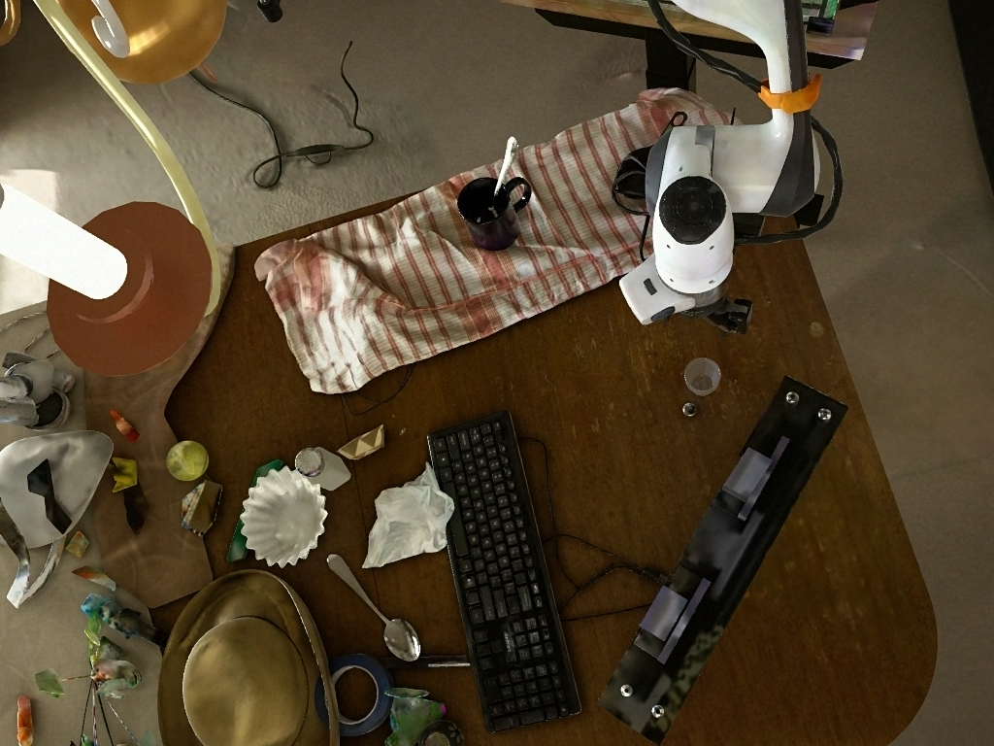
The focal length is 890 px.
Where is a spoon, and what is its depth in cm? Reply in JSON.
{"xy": [402, 631], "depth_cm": 132.1}
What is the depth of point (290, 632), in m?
1.309
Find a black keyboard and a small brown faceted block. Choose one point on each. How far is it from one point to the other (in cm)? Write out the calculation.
Black keyboard: pixel (478, 479), depth ≈ 133.9 cm
Small brown faceted block: pixel (198, 523), depth ≈ 142.4 cm
Offset in the image plane ≈ 45.7 cm
Depth offset = 142.4 - 133.9 = 8.5 cm
Distance = √(offset in the image plane² + depth offset²) = √(45.7² + 8.5²) = 46.5 cm
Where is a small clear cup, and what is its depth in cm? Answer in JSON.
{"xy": [704, 368], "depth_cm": 130.8}
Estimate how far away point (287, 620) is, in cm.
132.2
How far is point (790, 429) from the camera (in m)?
1.028
